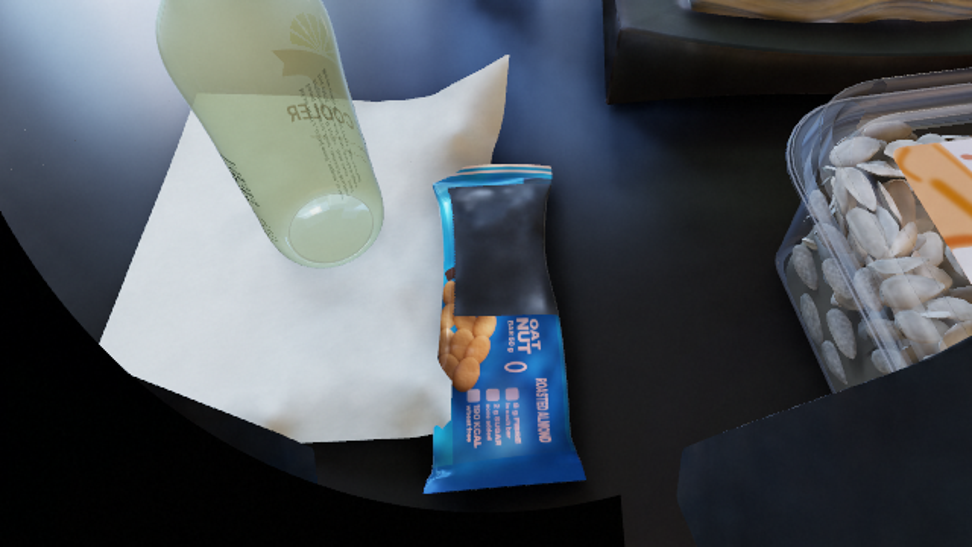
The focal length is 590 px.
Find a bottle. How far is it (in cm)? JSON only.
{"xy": [233, 50], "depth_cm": 15.0}
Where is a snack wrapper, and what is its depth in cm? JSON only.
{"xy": [489, 386], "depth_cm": 19.9}
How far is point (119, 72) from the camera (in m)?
0.305
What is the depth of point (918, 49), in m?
0.250
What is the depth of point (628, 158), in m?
0.265
